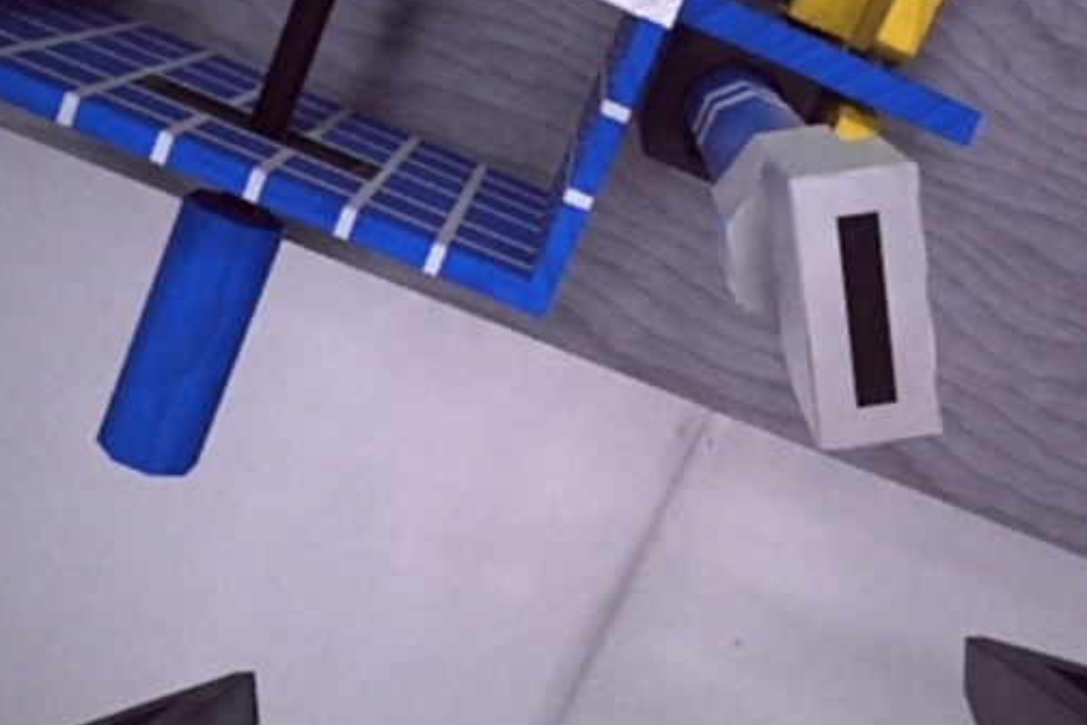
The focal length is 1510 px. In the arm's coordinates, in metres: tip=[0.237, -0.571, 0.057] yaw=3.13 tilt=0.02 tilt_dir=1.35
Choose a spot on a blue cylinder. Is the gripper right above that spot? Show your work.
Blue cylinder: at (195, 279)
Spot straight below the gripper: (610, 260)
Offset right in the picture ≈ -0.058 m
Offset up in the picture ≈ 0.009 m
Picture right, in the arm's axes = (cos(yaw), sin(yaw)) = (cos(3.13), sin(3.13)) = (-1.000, 0.012)
Picture up, in the arm's axes = (-sin(yaw), cos(yaw)) = (-0.012, -1.000)
Move = offset right × picture right + offset up × picture up = -0.058 × (-1.000, 0.012) + 0.009 × (-0.012, -1.000) = (0.058, -0.010) m
Goal = tip + move = (0.237, -0.571) + (0.058, -0.010) = (0.295, -0.581) m
Length of the move = √(0.058² + (-0.010)²) = 0.059 m
Lined up (within 0.02 m)? 0.059 ≥ 0.02, so no
